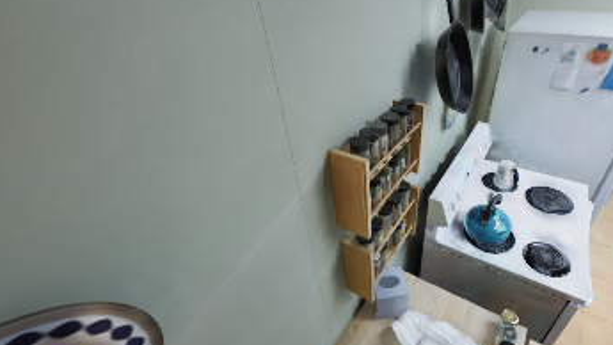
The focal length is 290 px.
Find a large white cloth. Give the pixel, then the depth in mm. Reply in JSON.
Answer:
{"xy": [437, 344], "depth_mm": 866}

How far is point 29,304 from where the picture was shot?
1.132 feet

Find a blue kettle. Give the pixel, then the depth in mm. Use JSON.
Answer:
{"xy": [473, 217], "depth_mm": 1152}

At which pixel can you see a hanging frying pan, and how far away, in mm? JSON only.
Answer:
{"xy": [455, 96], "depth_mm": 905}

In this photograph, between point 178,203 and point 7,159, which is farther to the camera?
point 178,203

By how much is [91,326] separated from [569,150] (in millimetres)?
1930

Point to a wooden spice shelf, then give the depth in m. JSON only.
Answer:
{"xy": [359, 214], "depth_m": 0.675}

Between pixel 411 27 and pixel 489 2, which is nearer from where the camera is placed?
pixel 411 27

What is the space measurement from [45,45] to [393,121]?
0.571 m

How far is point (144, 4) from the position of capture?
33.4cm

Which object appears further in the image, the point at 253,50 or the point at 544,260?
the point at 544,260

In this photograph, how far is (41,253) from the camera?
0.339 meters

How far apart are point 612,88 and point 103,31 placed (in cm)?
178.8

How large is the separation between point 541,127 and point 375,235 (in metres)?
1.299

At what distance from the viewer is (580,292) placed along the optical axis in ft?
2.916

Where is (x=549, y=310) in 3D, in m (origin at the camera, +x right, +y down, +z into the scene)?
(0.989, 0.556, 0.986)

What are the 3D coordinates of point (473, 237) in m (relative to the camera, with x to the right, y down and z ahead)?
(0.753, 0.287, 1.153)

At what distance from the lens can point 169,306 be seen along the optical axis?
0.462 meters

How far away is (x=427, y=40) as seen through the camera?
868 millimetres

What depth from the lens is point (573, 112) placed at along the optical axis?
1.228 meters

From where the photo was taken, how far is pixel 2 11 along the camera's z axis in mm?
275
